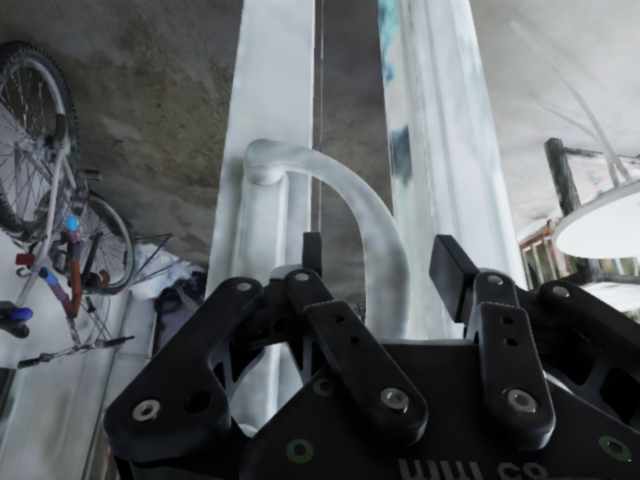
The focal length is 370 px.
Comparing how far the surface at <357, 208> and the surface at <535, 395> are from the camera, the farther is the surface at <357, 208>.
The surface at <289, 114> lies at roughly 10.0 inches from the camera.
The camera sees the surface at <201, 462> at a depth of 2.9 inches.
